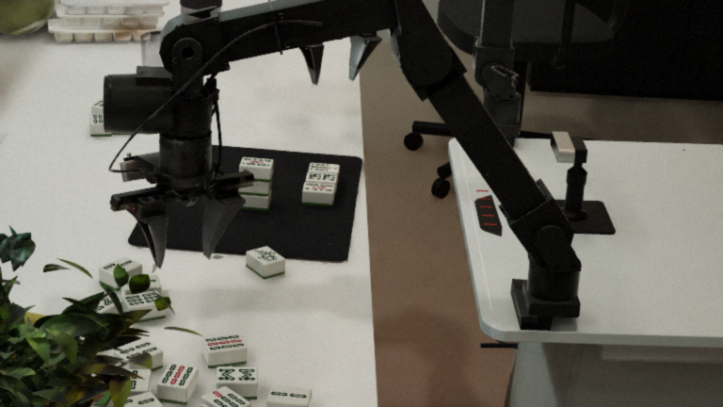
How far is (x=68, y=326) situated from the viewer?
3.565 ft

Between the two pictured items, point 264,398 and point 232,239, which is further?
point 232,239

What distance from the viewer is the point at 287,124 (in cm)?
217.4

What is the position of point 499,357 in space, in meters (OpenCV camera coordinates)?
(0.311, 0.347, 3.023)

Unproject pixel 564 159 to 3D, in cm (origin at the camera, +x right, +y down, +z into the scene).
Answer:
(27.6, -6.0, 182.4)

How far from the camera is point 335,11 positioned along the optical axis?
1411mm

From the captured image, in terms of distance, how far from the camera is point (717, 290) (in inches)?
67.12

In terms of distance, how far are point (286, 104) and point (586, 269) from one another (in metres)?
0.714

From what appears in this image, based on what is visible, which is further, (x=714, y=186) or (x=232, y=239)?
(x=714, y=186)

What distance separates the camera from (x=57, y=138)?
6.757ft

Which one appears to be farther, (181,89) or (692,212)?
(692,212)

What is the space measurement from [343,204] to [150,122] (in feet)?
1.679

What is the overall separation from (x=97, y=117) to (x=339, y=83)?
0.479 m

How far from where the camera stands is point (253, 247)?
5.721ft

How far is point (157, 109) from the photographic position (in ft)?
4.648

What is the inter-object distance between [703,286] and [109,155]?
885mm

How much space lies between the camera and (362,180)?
198.2cm
